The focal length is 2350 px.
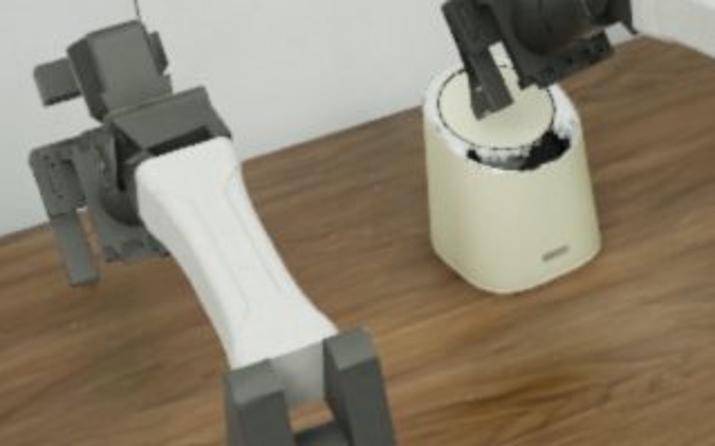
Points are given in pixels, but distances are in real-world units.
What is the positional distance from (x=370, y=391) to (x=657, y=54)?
1066 millimetres

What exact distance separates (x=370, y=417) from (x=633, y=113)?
0.963m

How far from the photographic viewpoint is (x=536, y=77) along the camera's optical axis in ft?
6.364

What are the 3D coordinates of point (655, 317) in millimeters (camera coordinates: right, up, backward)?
(257, -81, -2022)

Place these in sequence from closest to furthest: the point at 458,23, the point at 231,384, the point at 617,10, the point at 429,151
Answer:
the point at 231,384, the point at 617,10, the point at 458,23, the point at 429,151

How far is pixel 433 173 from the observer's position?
2.077 m

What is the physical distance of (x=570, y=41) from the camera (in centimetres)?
190.0

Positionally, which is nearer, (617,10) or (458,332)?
(617,10)

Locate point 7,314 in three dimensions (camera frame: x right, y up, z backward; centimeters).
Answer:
(-31.4, -8.3, -212.3)

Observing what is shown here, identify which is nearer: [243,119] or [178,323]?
[178,323]

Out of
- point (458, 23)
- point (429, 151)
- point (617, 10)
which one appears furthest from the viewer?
point (429, 151)

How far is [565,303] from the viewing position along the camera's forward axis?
2.051 meters

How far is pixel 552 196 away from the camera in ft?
6.684

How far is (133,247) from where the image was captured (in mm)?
1675

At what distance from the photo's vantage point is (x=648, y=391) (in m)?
1.942

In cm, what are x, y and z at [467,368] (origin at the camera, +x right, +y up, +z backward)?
(9.3, -12.4, -199.1)

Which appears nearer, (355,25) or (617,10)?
(617,10)

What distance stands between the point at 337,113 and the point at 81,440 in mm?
567

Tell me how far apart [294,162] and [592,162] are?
289 millimetres

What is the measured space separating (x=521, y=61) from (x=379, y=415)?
61.2 centimetres

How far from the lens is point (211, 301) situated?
143.4cm

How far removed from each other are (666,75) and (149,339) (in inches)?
24.11

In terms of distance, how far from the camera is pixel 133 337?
2.076 meters
